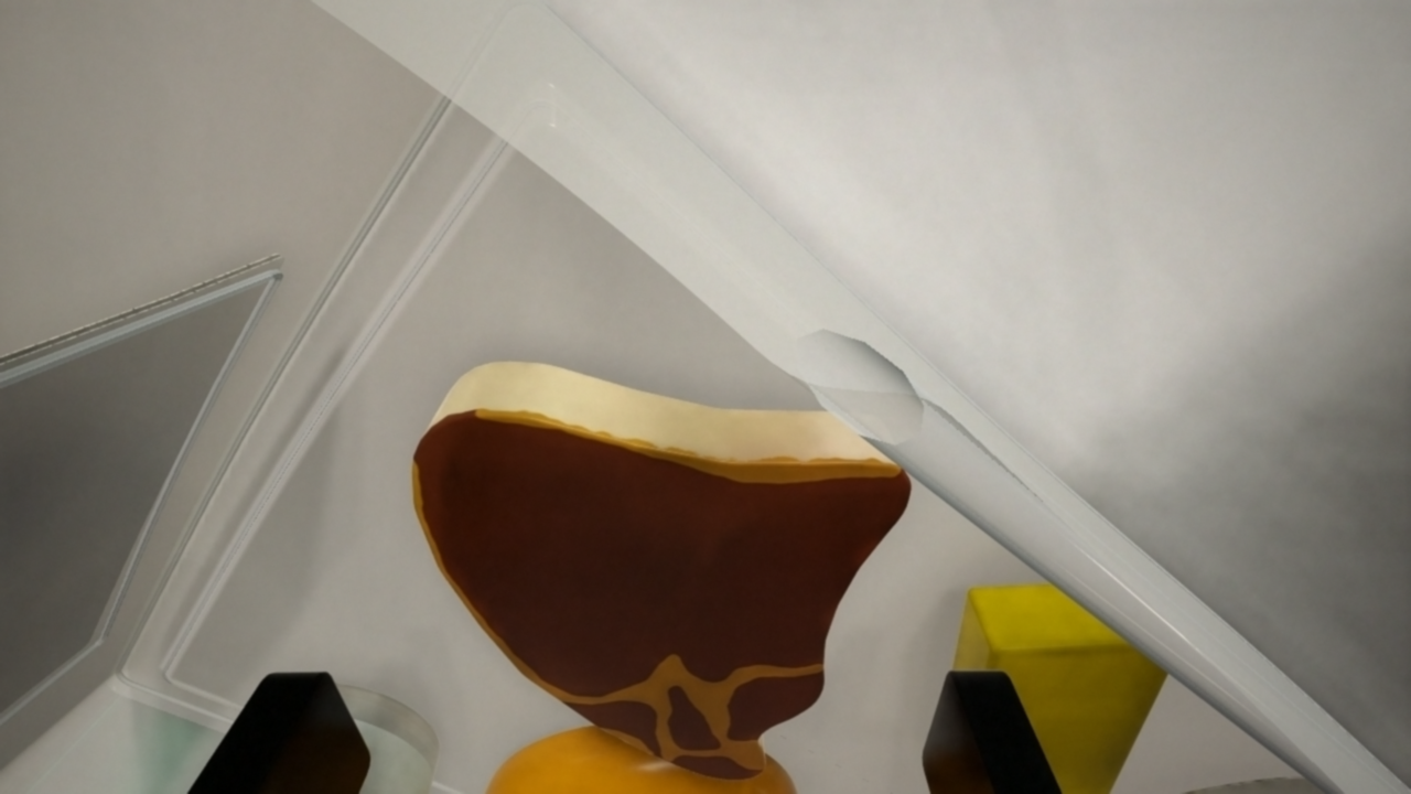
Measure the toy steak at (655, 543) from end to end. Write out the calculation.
Real size ≈ 6.4 cm
Opposite edges: (422, 437), (831, 624)
Apparent size = √((831 - 422)² + (624 - 437)²) = 450 px
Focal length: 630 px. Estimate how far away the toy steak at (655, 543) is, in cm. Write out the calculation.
Depth = focal length × real size / apparent size = 630 × 6.4 / 450 = 9.0 cm
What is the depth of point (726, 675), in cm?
10.4
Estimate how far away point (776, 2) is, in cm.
6.9
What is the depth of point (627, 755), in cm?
12.5
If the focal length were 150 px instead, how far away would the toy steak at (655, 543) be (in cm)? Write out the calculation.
Depth = focal length × real size / apparent size = 150 × 6.4 / 450 = 2.1 cm
